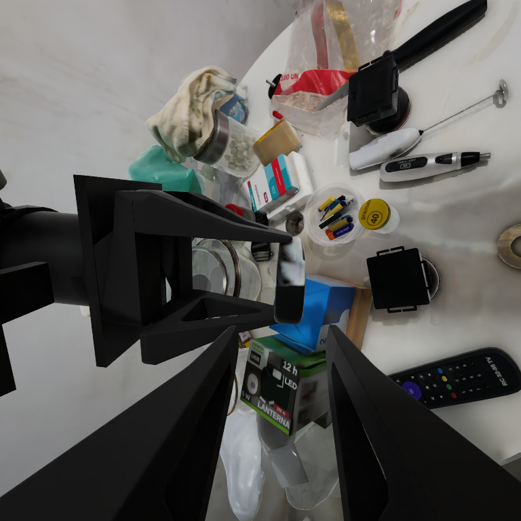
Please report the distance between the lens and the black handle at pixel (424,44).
~0.342 meters
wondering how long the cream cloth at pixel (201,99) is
~0.212 meters
